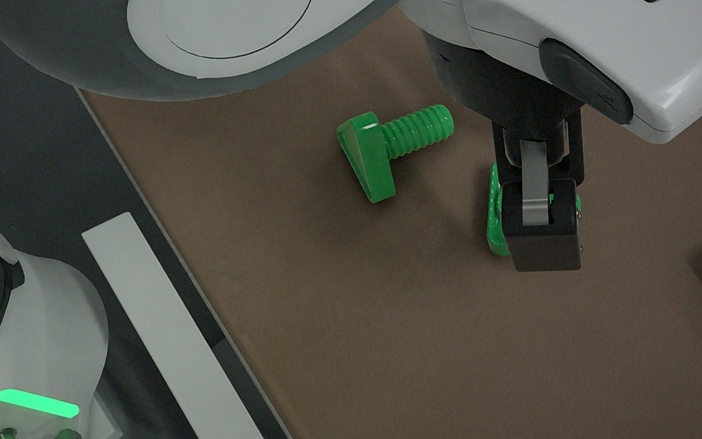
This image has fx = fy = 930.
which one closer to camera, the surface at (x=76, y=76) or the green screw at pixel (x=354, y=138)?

The surface at (x=76, y=76).

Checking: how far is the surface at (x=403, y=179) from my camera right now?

20.1 in.

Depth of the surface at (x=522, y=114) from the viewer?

12.9 in.

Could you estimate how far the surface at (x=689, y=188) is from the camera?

18.7 in.

